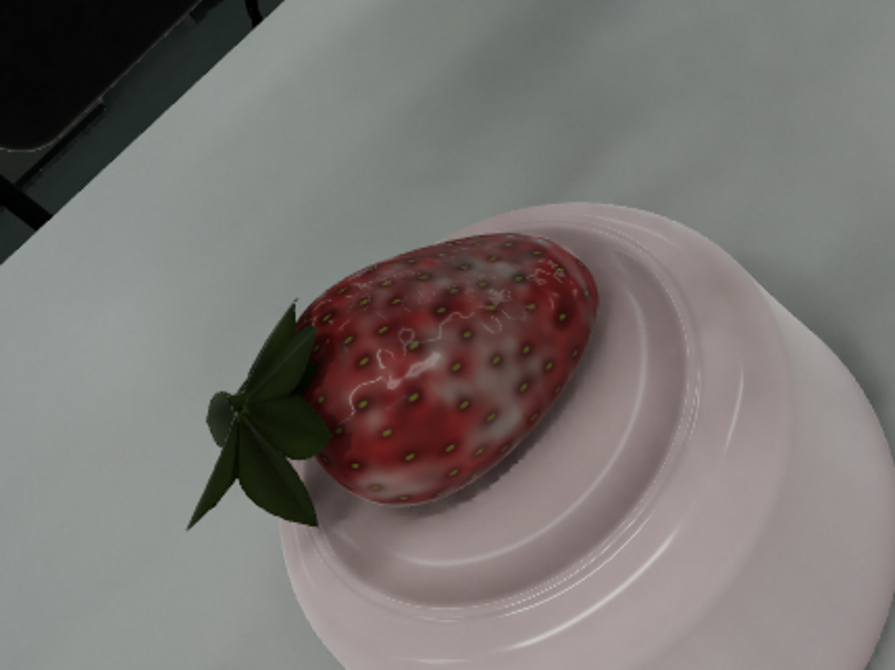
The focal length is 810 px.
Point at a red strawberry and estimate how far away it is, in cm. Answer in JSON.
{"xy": [423, 358], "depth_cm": 12.1}
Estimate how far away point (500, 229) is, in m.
0.170
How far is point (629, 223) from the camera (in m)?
0.151
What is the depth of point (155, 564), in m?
0.241
